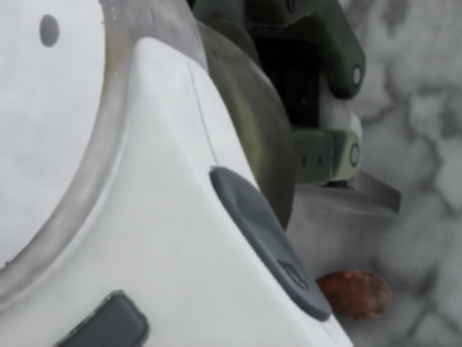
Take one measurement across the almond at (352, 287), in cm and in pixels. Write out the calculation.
Actual size ~ 1.3 cm
Endpoints: (352, 270), (352, 320)
Size in pixels = 320 - 270 = 50 px
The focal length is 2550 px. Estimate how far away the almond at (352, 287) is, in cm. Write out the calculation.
Distance = focal length * actual size / size in pixels = 2550 * 1.3 / 50 = 66.3 cm
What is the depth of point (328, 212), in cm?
66.4
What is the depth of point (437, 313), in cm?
64.8
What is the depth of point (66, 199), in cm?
42.3
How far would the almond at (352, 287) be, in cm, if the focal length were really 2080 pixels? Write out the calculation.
Distance = focal length * actual size / size in pixels = 2080 * 1.3 / 50 = 54.1 cm
